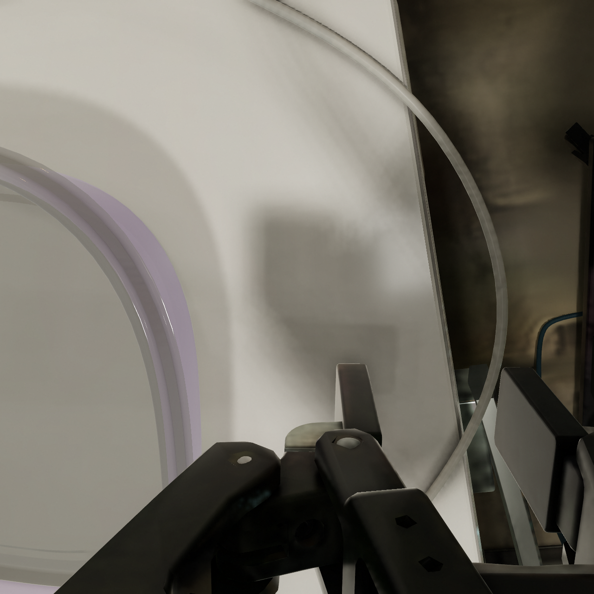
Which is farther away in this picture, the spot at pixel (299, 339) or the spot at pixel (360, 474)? The spot at pixel (299, 339).
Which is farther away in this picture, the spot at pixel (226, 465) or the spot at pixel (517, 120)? The spot at pixel (517, 120).
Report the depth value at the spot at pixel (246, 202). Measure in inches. 7.7 in.
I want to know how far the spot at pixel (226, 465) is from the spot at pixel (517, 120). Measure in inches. 40.1 in.
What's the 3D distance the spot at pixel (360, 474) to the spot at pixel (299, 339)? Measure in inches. 3.8 in.
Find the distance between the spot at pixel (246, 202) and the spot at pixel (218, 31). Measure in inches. 1.8 in.
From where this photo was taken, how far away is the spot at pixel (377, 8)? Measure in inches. 6.9 in.
